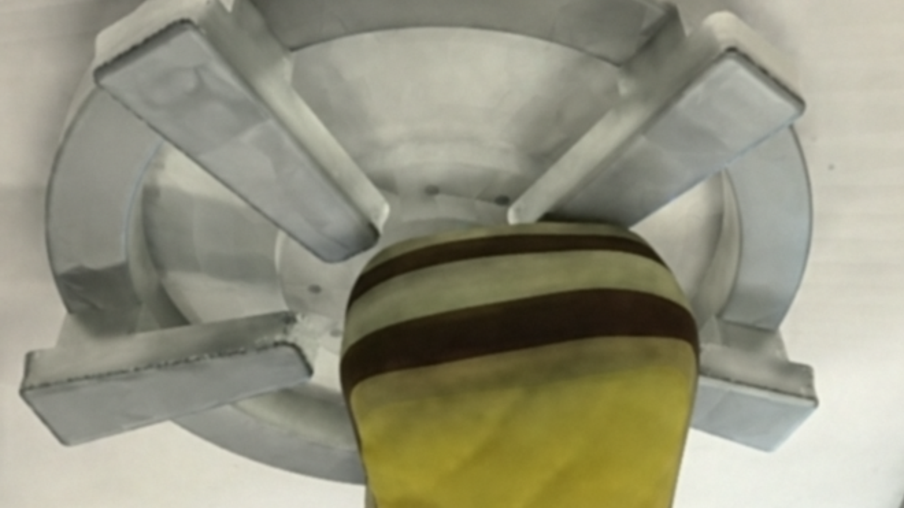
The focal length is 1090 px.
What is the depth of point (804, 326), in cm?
22.3
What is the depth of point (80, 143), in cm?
16.5
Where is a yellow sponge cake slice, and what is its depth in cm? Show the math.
Pixel: (549, 477)
Opposite edges: (365, 475), (687, 435)
Size in the image = √((687 − 365)² + (475 − 435)²) = 324 px
True size ≈ 4.3 cm
Depth = focal length × true size ÷ size in the image = 1090 × 4.3 ÷ 324 = 14.5 cm
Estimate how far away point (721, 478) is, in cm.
25.8
